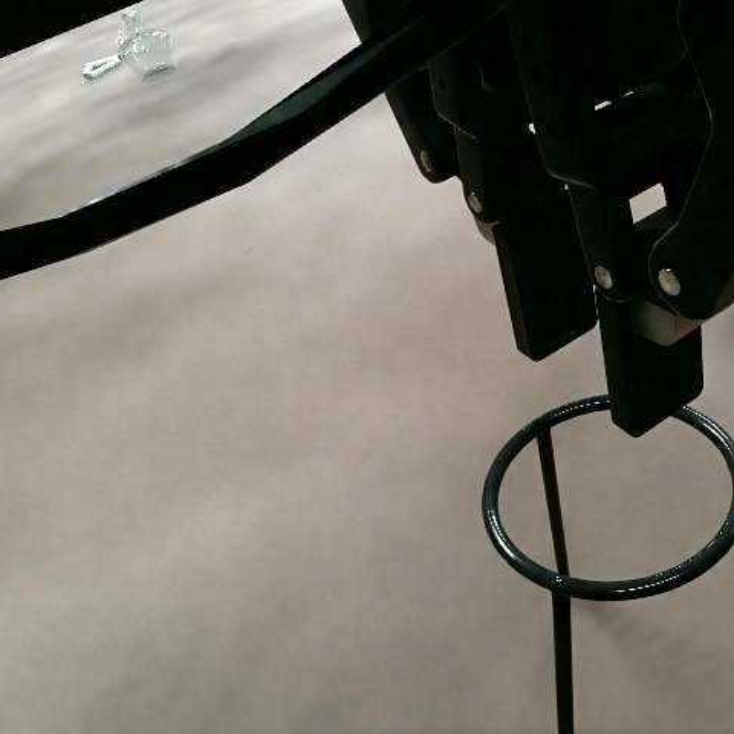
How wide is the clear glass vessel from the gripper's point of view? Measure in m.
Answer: 0.07
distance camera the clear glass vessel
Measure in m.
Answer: 1.21
